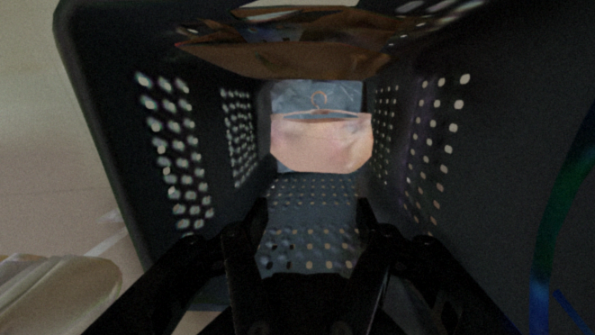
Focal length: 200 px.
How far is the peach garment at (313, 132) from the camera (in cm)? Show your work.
Actual size ~ 29.3 cm
Opposite edges: (271, 132), (372, 132)
Size in pixels = 372 - 271 = 101 px
Distance from the camera = focal length * actual size / size in pixels = 200 * 29.3 / 101 = 58.0 cm
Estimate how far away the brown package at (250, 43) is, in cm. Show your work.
Actual size ~ 22.7 cm
Opposite edges: (178, 43), (386, 43)
Size in pixels = 386 - 178 = 208 px
Distance from the camera = focal length * actual size / size in pixels = 200 * 22.7 / 208 = 21.8 cm
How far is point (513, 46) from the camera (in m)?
0.195
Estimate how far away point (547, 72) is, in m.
0.169
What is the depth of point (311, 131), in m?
0.561
